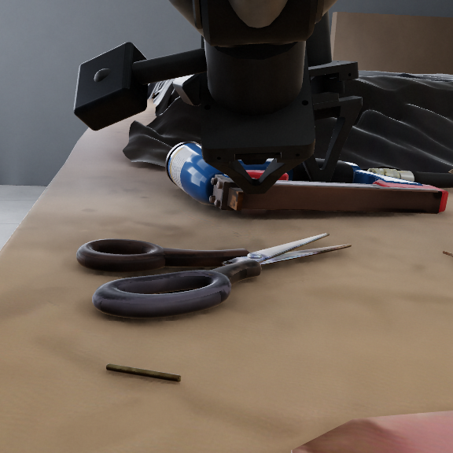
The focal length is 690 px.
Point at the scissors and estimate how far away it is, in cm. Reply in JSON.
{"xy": [133, 299], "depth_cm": 32.2}
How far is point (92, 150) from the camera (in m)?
0.834
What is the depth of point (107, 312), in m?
0.323
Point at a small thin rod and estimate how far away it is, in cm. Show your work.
Pixel: (152, 374)
Opposite edges: (106, 366), (181, 379)
Size in the image = √((181 - 106)² + (379 - 366)²) = 76 px
Real size ≈ 3.0 cm
Distance from the camera = focal length · real size / size in the image = 690 · 3.0 / 76 = 27.2 cm
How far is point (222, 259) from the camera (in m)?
0.400
